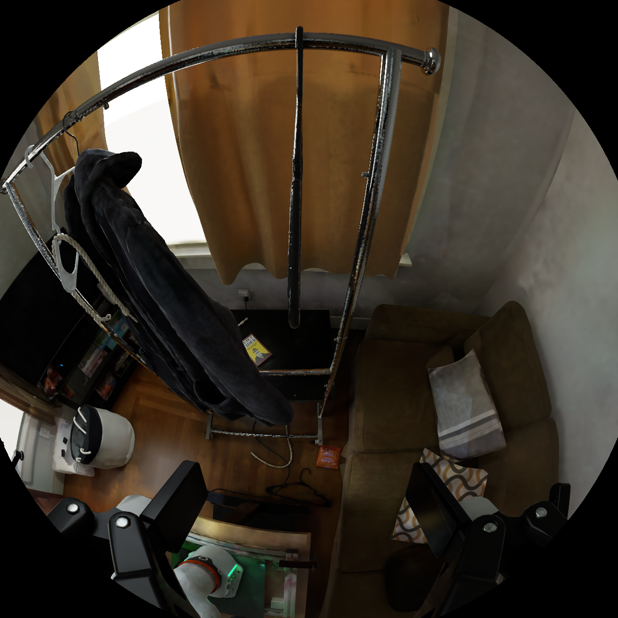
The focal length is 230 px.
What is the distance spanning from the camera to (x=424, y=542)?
0.48m

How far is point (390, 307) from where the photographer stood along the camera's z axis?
127.1 cm

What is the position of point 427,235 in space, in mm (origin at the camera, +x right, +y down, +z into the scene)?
(655, -406, 1121)

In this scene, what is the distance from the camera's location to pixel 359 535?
637mm

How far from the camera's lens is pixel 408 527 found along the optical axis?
563 mm

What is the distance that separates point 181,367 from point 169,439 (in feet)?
4.14

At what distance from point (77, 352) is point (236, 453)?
1352 millimetres

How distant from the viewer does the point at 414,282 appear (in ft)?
4.63

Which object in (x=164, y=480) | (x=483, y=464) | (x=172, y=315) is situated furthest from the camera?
(x=164, y=480)

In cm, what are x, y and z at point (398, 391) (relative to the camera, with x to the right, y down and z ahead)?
(45.9, 42.5, 107.0)

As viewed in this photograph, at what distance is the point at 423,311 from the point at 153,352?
134.7 centimetres

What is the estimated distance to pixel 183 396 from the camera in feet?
2.81

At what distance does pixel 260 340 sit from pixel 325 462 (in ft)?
2.83

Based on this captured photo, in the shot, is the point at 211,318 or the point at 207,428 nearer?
the point at 211,318

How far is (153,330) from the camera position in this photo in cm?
40.8

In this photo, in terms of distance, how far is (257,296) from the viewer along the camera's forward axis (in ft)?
5.36

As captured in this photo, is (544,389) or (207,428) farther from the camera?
(207,428)
